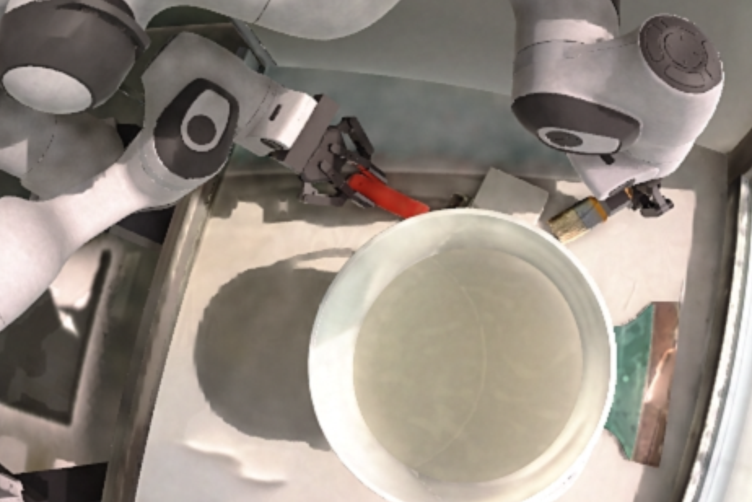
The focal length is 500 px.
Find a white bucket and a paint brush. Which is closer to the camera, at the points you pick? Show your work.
White bucket: at (471, 323), depth ~ 47.7 cm
Paint brush: at (588, 209), depth ~ 62.0 cm
Comparison: 47.7 < 62.0
Closer to the camera: white bucket
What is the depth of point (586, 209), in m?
0.62
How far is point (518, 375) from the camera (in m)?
0.46
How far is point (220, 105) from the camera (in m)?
0.47
